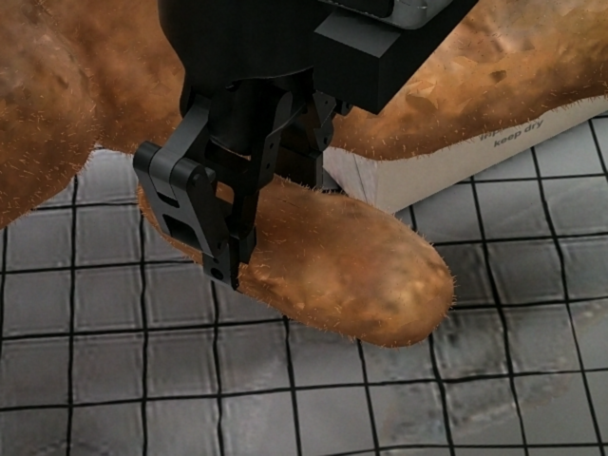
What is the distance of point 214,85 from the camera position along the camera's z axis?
1.975 feet

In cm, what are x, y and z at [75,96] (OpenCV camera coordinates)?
(-9.8, -5.6, 70.9)

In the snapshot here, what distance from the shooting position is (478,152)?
938mm

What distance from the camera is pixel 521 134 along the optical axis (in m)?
0.951

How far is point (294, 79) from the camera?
2.110 ft

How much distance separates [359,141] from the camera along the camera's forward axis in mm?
738

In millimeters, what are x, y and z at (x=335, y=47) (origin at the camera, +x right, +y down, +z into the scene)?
(10, -59, 541)

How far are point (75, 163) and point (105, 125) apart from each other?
0.026 m

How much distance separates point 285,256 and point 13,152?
0.123 m

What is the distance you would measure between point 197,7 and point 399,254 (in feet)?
0.479

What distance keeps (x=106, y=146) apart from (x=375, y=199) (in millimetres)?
210

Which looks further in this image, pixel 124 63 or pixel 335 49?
pixel 124 63

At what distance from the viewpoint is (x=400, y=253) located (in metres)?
0.668

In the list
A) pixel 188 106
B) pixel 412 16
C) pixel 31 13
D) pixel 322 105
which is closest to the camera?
pixel 412 16

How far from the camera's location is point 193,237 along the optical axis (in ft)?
2.107

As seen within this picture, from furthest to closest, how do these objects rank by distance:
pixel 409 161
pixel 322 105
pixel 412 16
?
pixel 409 161 → pixel 322 105 → pixel 412 16

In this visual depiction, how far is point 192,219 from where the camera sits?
2.037ft

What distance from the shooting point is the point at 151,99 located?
719 mm

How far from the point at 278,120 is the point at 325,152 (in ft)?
1.050

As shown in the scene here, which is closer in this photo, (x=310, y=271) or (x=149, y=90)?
(x=310, y=271)

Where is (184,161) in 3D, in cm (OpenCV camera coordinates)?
(-4.3, -2.4, 60.1)

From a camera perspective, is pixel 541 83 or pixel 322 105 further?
pixel 541 83
